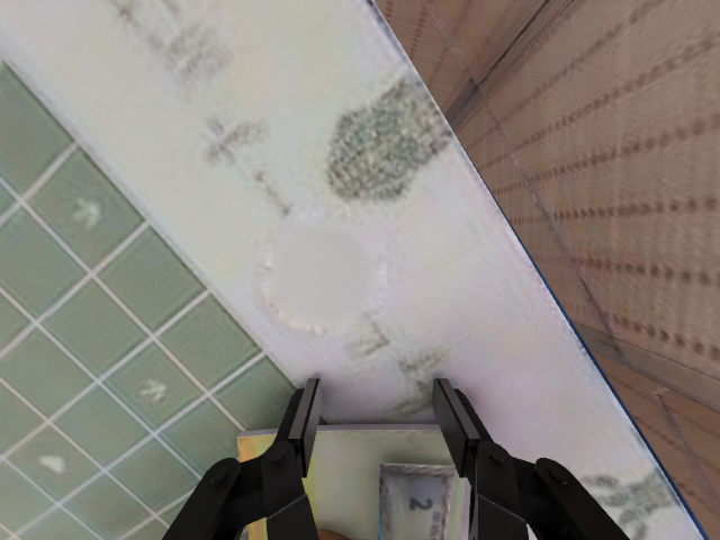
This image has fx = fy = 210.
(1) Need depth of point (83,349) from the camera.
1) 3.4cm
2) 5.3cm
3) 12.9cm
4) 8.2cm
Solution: 3
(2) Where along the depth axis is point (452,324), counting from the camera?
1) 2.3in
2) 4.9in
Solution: 2
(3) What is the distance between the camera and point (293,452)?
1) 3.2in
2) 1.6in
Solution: 1
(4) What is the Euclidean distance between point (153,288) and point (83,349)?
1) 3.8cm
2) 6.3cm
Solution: 2
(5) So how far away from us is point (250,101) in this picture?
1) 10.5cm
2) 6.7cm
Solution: 1
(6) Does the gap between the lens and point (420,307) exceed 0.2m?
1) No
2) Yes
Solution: 1
